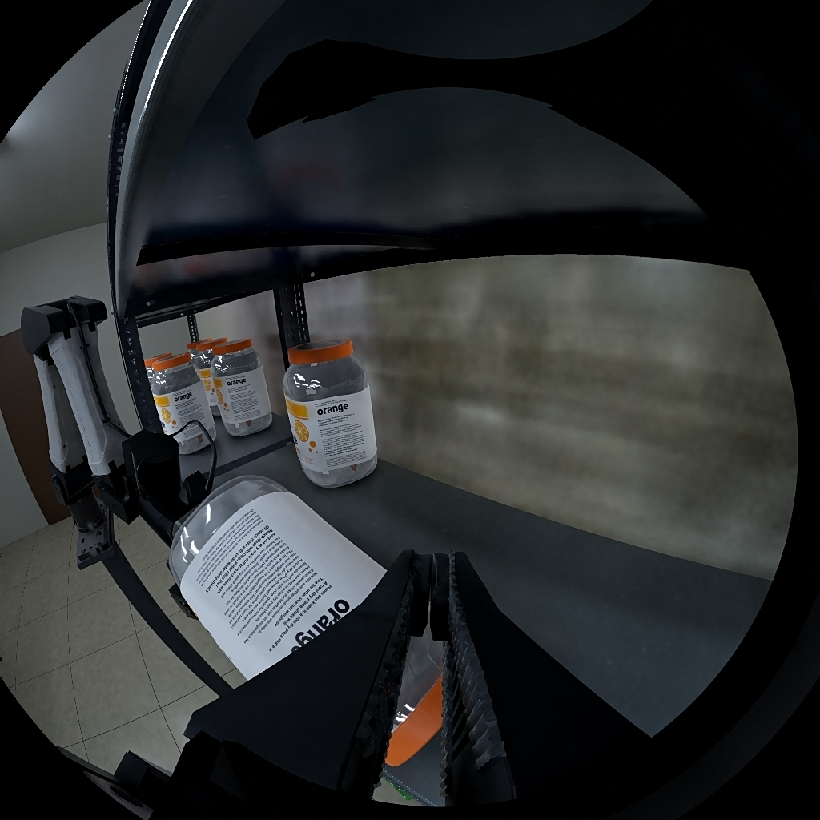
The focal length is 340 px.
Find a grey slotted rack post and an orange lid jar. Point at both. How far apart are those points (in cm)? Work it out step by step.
Grey slotted rack post: at (114, 172), depth ≈ 31.5 cm
Orange lid jar: at (321, 371), depth ≈ 49.4 cm
Gap across the image ≈ 51.8 cm
Depth gap = 49.4 - 31.5 = 17.9 cm
Distance = sqrt(gap across the image^2 + depth gap^2) = sqrt(51.8^2 + 17.9^2) = 54.8 cm
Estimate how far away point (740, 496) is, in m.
0.462
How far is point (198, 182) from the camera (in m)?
0.109
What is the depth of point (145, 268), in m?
0.245
